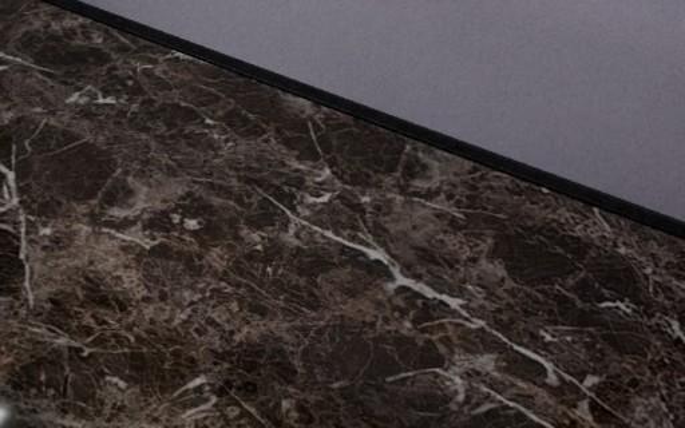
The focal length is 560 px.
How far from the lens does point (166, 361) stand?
0.386 metres

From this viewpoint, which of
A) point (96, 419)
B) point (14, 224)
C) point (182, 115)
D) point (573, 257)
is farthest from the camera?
point (182, 115)

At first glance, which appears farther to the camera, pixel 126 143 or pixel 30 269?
pixel 126 143

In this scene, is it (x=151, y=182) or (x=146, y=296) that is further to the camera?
(x=151, y=182)

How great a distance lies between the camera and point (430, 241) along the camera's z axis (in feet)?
1.523

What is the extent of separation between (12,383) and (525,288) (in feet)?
1.227

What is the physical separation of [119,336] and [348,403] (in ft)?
0.544

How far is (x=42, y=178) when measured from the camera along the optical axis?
1.503 feet

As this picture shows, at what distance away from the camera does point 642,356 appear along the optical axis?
42.7 cm

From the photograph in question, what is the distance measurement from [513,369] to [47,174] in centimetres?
39.7

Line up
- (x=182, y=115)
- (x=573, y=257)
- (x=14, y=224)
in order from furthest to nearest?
(x=182, y=115) → (x=573, y=257) → (x=14, y=224)

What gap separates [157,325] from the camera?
0.400 meters

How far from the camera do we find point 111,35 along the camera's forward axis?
56.0cm

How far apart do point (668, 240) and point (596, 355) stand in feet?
0.468

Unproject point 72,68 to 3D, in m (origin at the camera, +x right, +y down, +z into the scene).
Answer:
(-0.254, -0.137, 0.529)

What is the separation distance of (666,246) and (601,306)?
0.317 ft

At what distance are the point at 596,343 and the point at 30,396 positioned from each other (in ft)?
1.317

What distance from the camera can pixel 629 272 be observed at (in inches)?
18.43

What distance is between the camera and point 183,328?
401 millimetres

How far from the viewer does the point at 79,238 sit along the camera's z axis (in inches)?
16.98

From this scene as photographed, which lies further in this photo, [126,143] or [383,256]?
[126,143]

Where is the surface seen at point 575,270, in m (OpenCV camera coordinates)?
(0.192, 0.047, 0.463)

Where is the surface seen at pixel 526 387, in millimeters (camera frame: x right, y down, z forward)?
(132, 124, 403)
